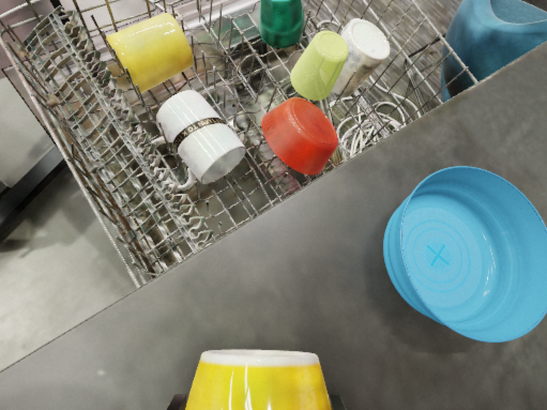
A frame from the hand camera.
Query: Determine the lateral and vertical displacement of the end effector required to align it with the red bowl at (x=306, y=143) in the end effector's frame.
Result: To center the red bowl at (x=306, y=143) on the tool axis, the gripper moves 55 mm right and 207 mm up.
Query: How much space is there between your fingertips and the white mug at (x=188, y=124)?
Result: Straight-line range from the fingertips to the white mug at (x=188, y=124): 362 mm.
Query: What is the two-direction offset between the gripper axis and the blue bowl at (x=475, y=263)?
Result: The planar move that aligns the end effector with the blue bowl at (x=475, y=263) is 176 mm right and 70 mm up.
